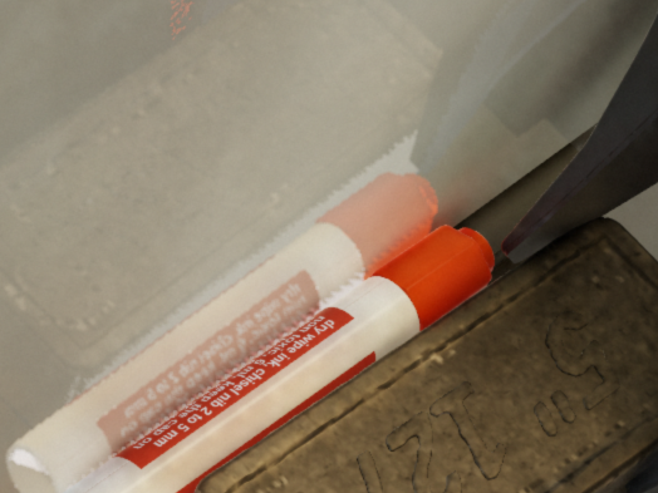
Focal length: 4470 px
Operator: From where this photo was taken, how far away is the spot at pixel (185, 364)?
[1] 1688 mm [2] 899 mm
Robot: 2
Operator: Estimate how far from the lens the eraser seen at (570, 399) is.
[1] 941 mm [2] 1676 mm [3] 5322 mm [4] 2987 mm
Robot: 1
Operator: Find the distance between the eraser seen at (570, 399) and the spot at pixel (545, 335). [mm]
Robot: 16 mm
Operator: Does the spot at pixel (422, 212) fall at a range of less than 410 mm from the camera?
[1] Yes [2] No
Robot: 2
Operator: What distance separates the spot at pixel (550, 395) from the camera?
[1] 940 mm [2] 541 mm [3] 1632 mm [4] 2834 mm
Robot: 1
